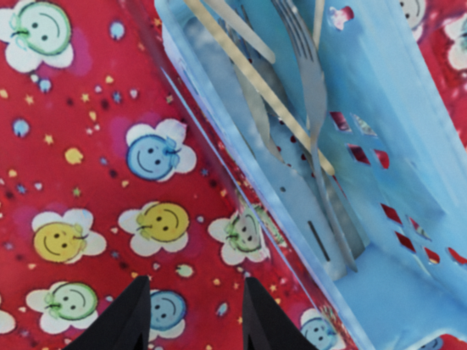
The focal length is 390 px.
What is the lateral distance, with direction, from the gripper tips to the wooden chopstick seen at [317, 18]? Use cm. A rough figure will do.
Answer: right 5
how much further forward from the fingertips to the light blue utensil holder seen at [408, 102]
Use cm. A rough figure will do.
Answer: 6
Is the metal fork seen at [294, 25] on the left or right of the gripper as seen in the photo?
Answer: right
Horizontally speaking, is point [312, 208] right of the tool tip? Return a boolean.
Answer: true
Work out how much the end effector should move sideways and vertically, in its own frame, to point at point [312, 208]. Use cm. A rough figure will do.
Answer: right 7, then down 5
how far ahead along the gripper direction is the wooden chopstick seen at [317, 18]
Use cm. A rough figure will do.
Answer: 9
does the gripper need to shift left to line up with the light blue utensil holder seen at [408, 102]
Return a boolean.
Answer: false
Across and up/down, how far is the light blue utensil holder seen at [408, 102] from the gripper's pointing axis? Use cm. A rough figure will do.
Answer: right 7, then up 4
